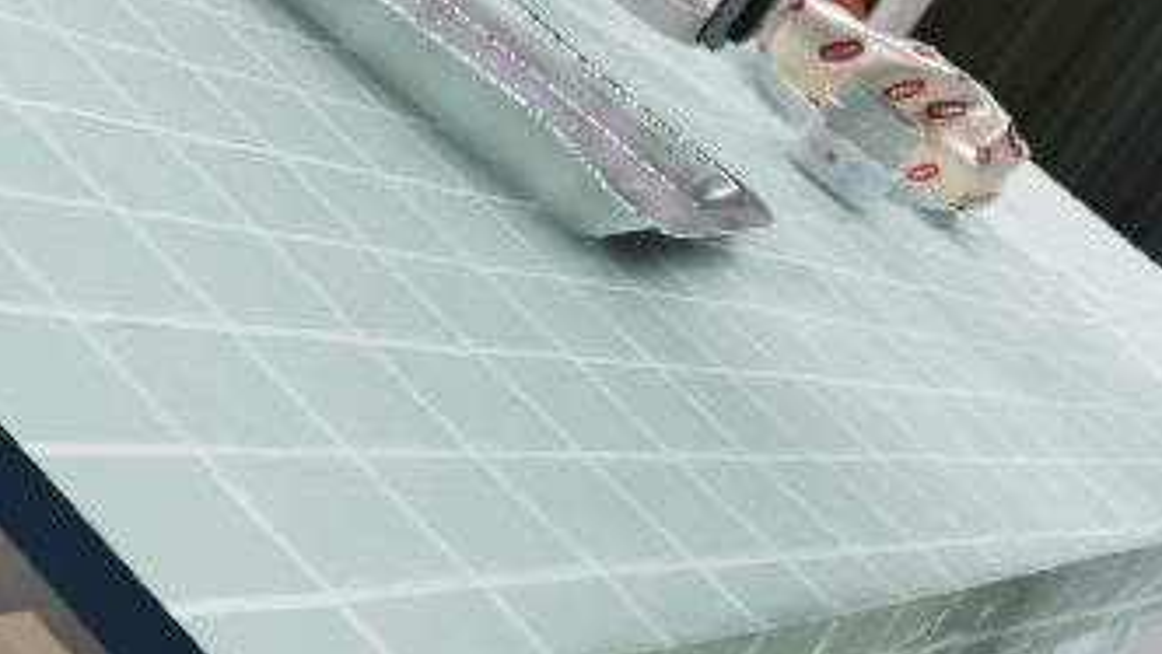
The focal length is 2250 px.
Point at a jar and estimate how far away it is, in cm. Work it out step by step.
Pixel: (852, 173)
Endpoints: (812, 112), (897, 178)
Span in the image = √((897 − 812)² + (178 − 112)²) = 108 px
Actual span ≈ 4.8 cm
Depth = focal length × actual span ÷ span in the image = 2250 × 4.8 ÷ 108 = 100.0 cm
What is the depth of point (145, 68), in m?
0.557
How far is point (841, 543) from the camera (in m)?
0.591
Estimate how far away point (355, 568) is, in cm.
39.8
